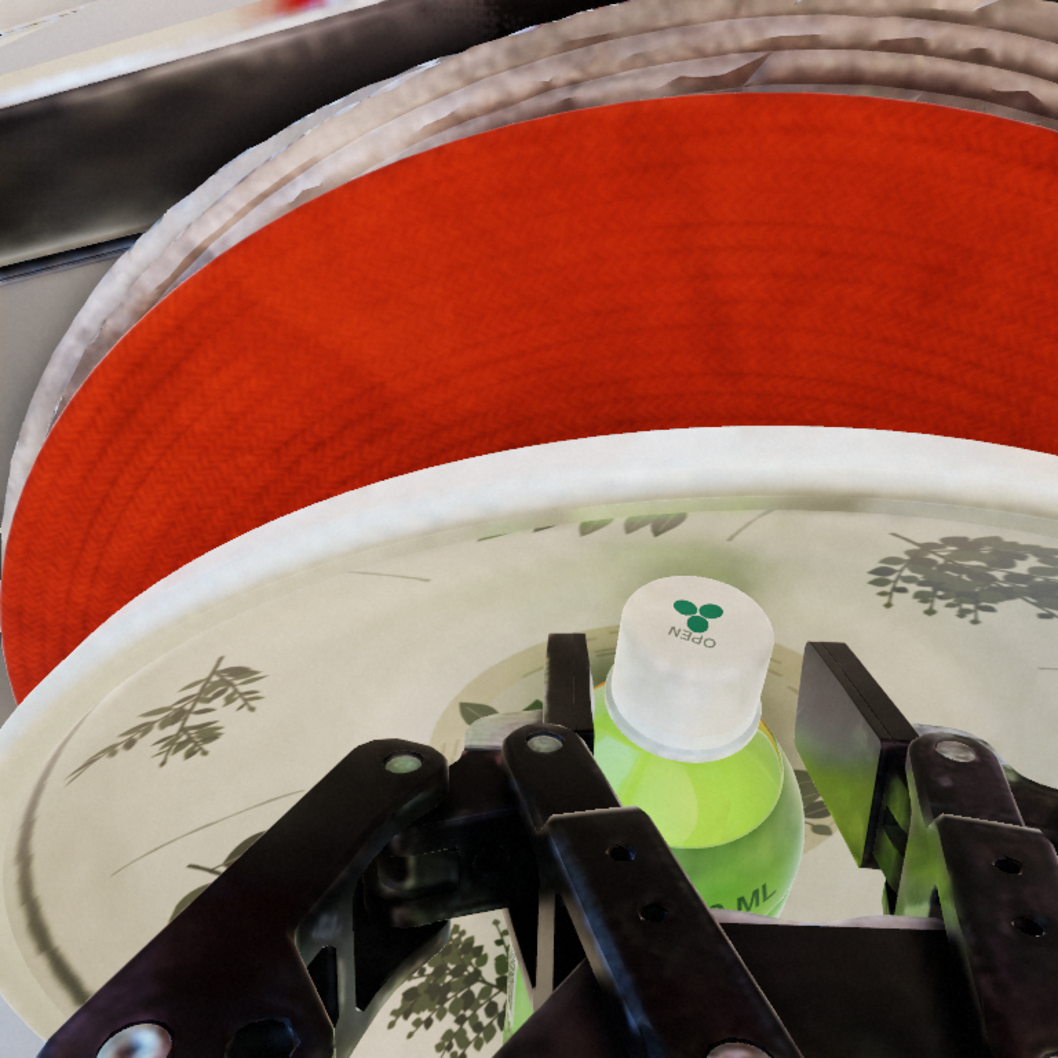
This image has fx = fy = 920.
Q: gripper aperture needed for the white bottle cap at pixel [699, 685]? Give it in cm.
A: 2.9
